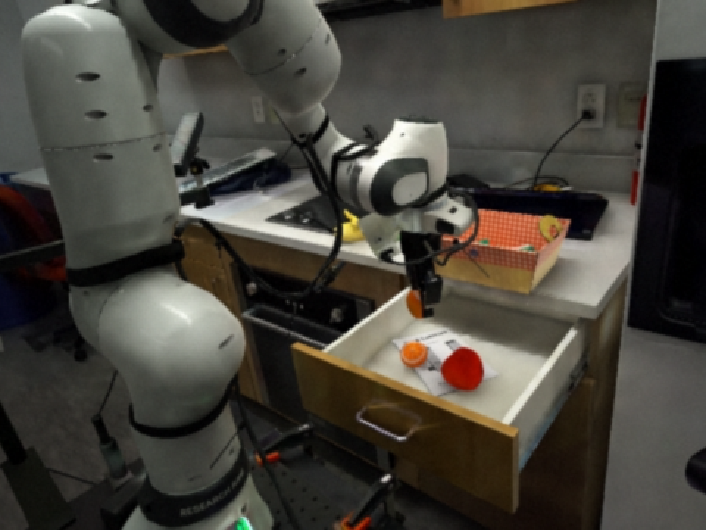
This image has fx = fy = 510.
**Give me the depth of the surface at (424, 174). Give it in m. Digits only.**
0.76

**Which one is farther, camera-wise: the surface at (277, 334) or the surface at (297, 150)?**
surface at (297, 150)

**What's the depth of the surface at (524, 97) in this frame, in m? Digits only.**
1.49

